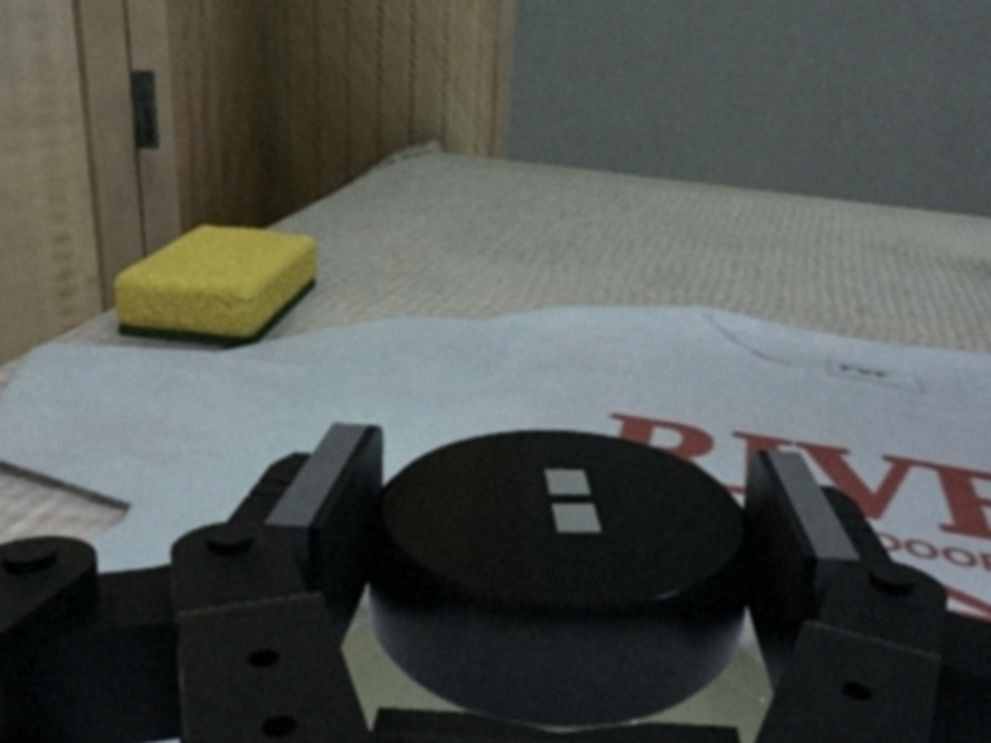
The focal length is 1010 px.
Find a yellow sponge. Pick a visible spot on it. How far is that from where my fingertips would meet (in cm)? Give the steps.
Where the fingertips would meet: pixel (563, 504), depth ≈ 15.3 cm
Yellow sponge: pixel (206, 281), depth ≈ 46.5 cm
Forward = object depth - fingertip depth = 46.5 - 15.3 = 31.2 cm
Right of the fingertips ≈ -17.4 cm
Down from the fingertips ≈ -5.6 cm
Straight-line distance = sqrt(forward^2 + right^2 + down^2) = sqrt(31.2^2 + (-17.4)^2 + (-5.6)^2) = 36.2 cm
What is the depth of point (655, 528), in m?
0.142
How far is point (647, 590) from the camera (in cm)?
12.7
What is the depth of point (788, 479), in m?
0.140
